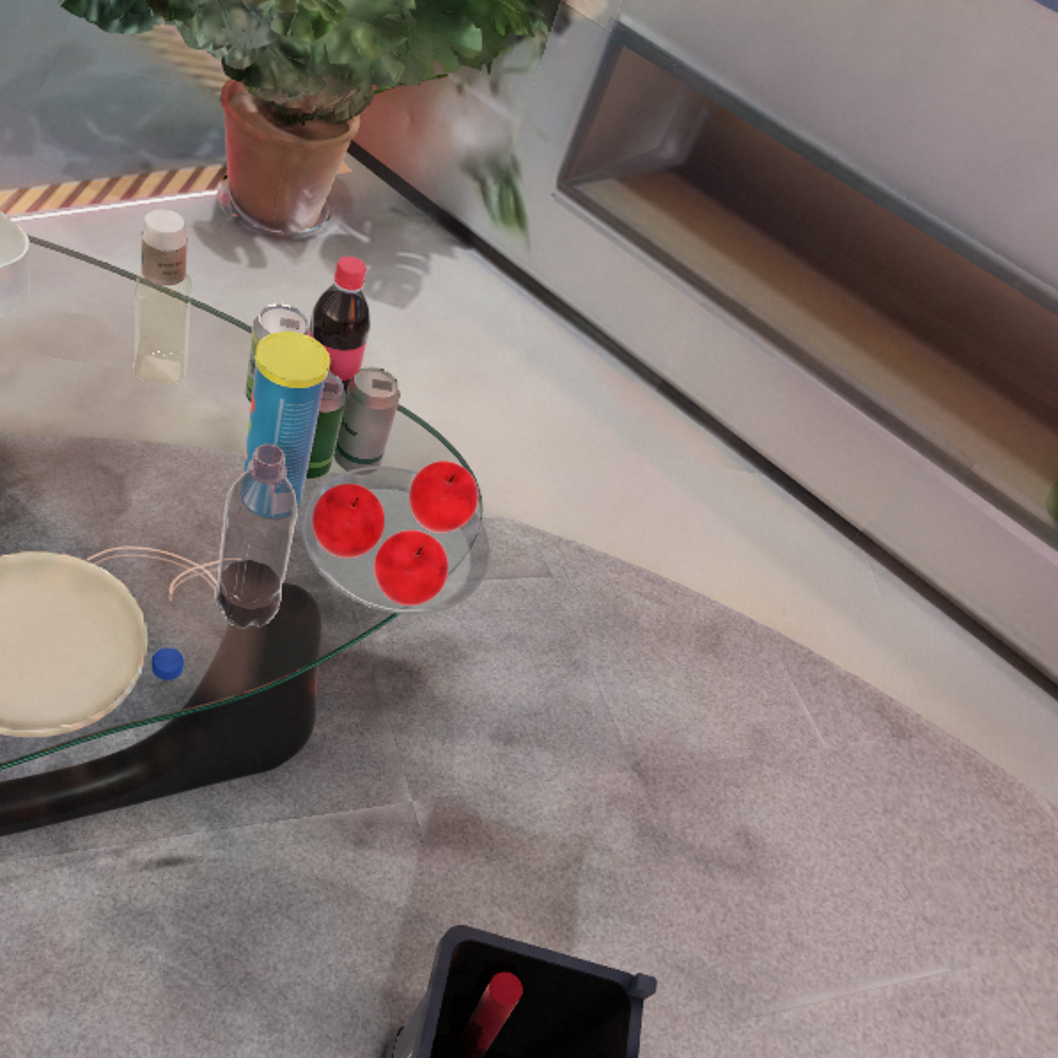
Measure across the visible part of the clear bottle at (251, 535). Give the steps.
Real span ≈ 6.2 cm
Edges: (223, 532), (292, 541)
Span in the image = √((292 − 223)² + (541 − 532)²) = 70 px
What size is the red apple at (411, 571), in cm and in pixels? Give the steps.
Real span ≈ 7.8 cm
Edges: (411, 529), (411, 606)
Span in the image = 606 − 529 = 77 px
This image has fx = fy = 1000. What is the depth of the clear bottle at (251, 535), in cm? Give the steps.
Depth = focal length × real span / span in the image = 1000 × 6.2 / 70 = 88.6 cm
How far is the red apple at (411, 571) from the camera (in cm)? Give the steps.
Depth = focal length × real span / span in the image = 1000 × 7.8 / 77 = 101.3 cm
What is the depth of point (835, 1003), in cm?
132.1
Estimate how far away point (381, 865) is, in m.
1.293
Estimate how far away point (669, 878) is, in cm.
137.6
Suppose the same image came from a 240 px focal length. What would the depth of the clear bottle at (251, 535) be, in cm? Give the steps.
Depth = focal length × real span / span in the image = 240 × 6.2 / 70 = 21.3 cm
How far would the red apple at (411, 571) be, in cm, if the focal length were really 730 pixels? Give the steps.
Depth = focal length × real span / span in the image = 730 × 7.8 / 77 = 73.9 cm
